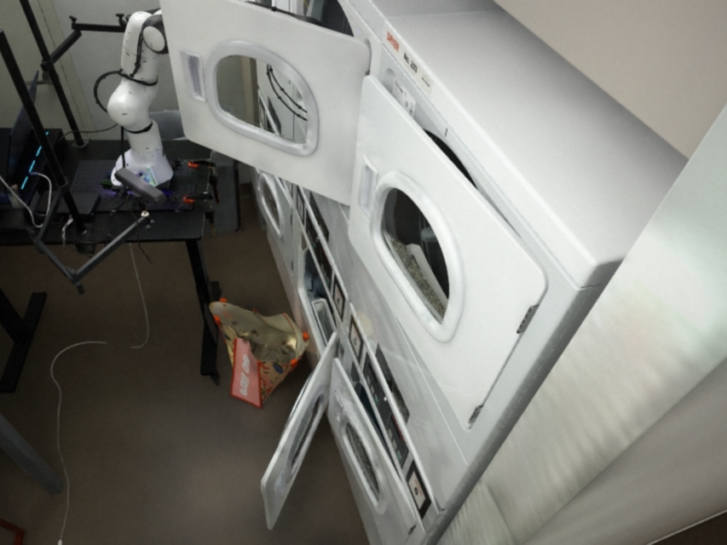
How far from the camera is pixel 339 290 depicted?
1787mm

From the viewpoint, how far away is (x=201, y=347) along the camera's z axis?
2.809 metres

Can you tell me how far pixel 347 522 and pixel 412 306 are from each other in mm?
1576

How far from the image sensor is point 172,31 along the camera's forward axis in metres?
1.347

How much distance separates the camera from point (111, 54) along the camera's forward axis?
2671mm

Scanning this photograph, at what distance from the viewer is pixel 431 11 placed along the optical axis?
1.070 m

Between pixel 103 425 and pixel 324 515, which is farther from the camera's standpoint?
pixel 103 425

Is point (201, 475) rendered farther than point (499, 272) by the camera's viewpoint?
Yes

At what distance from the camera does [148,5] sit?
2.567 meters

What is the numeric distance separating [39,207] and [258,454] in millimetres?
1408

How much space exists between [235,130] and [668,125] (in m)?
1.193

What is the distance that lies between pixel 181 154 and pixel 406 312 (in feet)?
4.755

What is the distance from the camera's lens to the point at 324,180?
4.725ft

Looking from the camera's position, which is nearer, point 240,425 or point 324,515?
point 324,515

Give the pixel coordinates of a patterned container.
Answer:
(252,376)

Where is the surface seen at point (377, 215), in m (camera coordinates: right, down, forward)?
(0.030, -0.126, 1.146)

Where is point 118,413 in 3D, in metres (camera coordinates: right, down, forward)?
(-1.189, 0.686, 2.525)

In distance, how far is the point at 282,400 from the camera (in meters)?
2.642

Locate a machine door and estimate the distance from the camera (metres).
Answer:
[364, 431], 1.709 metres
